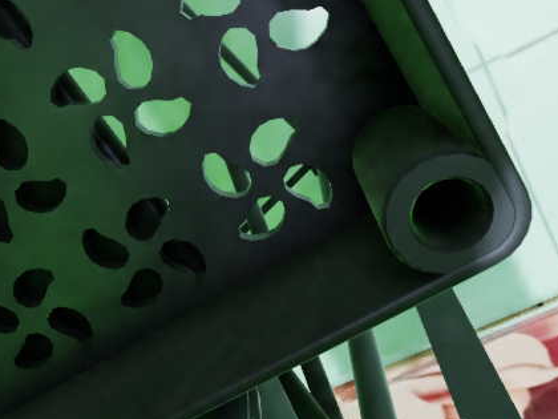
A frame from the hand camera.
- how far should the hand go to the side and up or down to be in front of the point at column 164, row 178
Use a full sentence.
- The lateral and vertical move bringing the gripper in line with the point at column 164, row 178 is 14 mm to the left and 37 mm up.
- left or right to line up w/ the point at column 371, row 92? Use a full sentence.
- Aligning the TCP with the point at column 371, row 92 requires a shift to the right.
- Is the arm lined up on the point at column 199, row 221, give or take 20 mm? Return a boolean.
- false
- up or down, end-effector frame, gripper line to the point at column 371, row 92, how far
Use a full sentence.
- From the hand camera's perspective, the point at column 371, row 92 is offset from the gripper centerline by 51 mm up.
